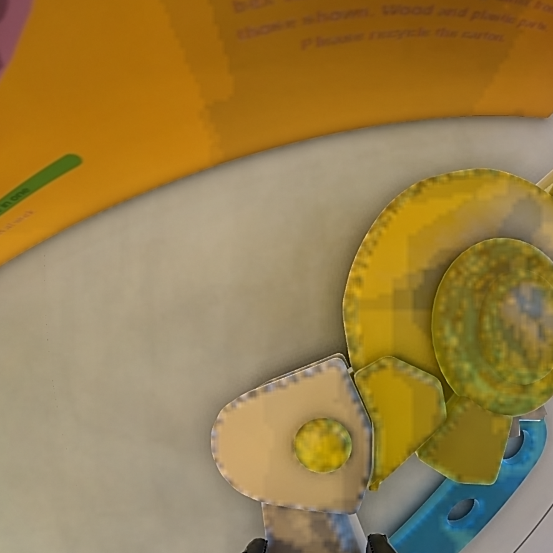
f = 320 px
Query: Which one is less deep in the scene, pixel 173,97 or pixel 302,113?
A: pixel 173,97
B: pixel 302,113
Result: A
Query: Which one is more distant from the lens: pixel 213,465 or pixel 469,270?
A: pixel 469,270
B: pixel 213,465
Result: B
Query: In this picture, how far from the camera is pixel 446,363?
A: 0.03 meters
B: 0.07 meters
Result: B
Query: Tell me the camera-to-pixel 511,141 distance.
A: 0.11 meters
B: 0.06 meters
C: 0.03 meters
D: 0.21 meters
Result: A
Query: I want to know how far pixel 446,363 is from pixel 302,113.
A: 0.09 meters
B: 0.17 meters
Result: A
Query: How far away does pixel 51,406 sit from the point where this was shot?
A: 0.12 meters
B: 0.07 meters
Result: A
